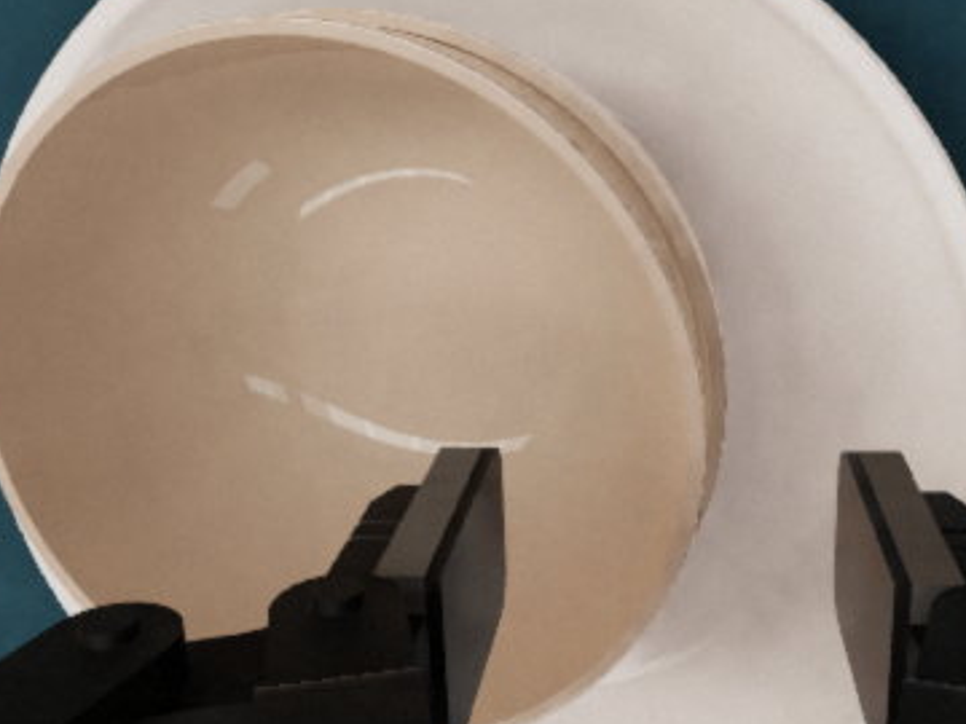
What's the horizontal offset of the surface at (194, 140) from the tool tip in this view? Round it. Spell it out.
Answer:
left: eight centimetres
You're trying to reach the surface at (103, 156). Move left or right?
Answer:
left
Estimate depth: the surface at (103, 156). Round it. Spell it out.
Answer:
twenty centimetres
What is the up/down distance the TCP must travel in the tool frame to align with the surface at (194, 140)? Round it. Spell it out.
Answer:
up: four centimetres
